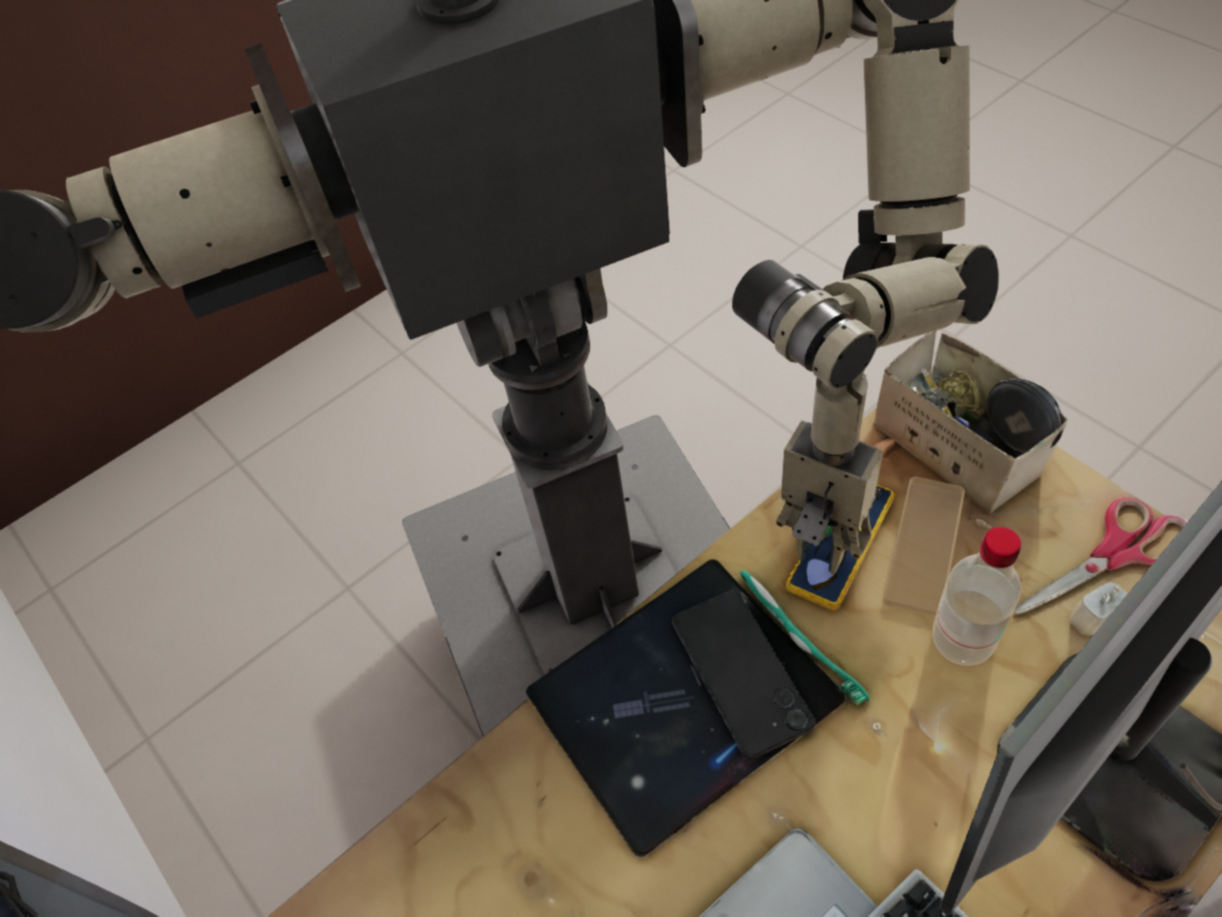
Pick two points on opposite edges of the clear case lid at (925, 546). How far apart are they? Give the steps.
Actual span ≈ 6.1 cm
Edge pixels: (896, 540), (953, 553)
Span in the image = √((953 − 896)² + (553 − 540)²) = 58 px
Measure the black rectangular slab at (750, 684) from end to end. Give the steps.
Actual span ≈ 17.0 cm
Edge pixels: (705, 600), (782, 742)
Span in the image = √((782 − 705)² + (742 − 600)²) = 162 px
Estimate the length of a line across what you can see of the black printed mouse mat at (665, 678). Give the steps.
Actual span ≈ 21.1 cm
Edge pixels: (621, 621), (743, 779)
Span in the image = √((743 − 621)² + (779 − 621)²) = 200 px
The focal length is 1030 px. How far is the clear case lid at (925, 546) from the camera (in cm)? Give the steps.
Depth = focal length × actual span / span in the image = 1030 × 6.1 / 58 = 108.3 cm
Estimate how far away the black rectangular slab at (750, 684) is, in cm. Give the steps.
Depth = focal length × actual span / span in the image = 1030 × 17.0 / 162 = 108.1 cm
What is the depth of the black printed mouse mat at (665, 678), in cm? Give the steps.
Depth = focal length × actual span / span in the image = 1030 × 21.1 / 200 = 108.7 cm
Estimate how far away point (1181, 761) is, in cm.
94.7
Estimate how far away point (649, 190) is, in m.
0.995
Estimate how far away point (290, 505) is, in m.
2.198
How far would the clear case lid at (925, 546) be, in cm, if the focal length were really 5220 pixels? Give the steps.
Depth = focal length × actual span / span in the image = 5220 × 6.1 / 58 = 549.0 cm
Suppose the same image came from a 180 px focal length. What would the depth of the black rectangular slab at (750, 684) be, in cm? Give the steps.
Depth = focal length × actual span / span in the image = 180 × 17.0 / 162 = 18.9 cm
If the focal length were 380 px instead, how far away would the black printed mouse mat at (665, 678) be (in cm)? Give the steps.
Depth = focal length × actual span / span in the image = 380 × 21.1 / 200 = 40.1 cm
